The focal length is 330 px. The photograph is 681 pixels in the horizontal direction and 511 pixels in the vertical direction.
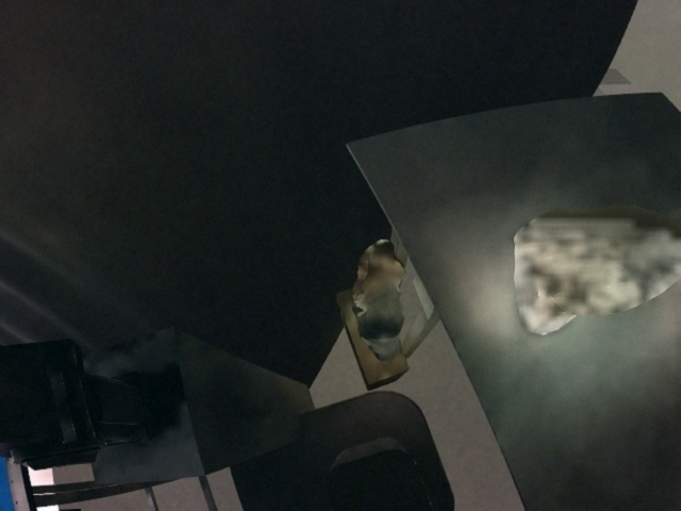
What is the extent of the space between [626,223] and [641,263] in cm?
4.5

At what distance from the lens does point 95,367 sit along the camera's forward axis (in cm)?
26.0

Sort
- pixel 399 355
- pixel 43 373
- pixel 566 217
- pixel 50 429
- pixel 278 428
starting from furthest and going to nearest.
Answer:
pixel 399 355, pixel 278 428, pixel 566 217, pixel 43 373, pixel 50 429

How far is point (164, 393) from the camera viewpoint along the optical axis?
24.8 centimetres

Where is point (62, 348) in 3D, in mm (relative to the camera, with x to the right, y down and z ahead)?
(-211, 71, 177)

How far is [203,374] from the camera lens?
11.91 inches

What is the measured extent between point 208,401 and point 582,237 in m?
0.359

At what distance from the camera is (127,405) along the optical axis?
0.209 m

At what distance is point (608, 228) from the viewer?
0.176 metres

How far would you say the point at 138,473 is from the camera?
213 millimetres

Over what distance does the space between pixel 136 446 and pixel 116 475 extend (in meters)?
0.045

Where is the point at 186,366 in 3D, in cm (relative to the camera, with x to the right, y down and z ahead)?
(-14.5, 10.5, 27.3)

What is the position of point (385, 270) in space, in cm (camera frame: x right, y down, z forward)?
(5.9, 2.0, 42.5)

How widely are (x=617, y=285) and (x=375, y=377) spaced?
0.563m

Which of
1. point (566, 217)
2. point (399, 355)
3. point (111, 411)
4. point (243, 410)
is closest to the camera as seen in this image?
point (111, 411)

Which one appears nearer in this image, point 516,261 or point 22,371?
point 22,371

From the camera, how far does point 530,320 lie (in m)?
0.248

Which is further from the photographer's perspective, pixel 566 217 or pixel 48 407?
pixel 566 217

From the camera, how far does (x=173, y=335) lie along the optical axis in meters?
0.272

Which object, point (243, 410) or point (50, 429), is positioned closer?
point (50, 429)

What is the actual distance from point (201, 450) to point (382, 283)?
0.321 m

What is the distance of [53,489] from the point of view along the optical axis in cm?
40.5

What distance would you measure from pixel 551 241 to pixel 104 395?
366 mm
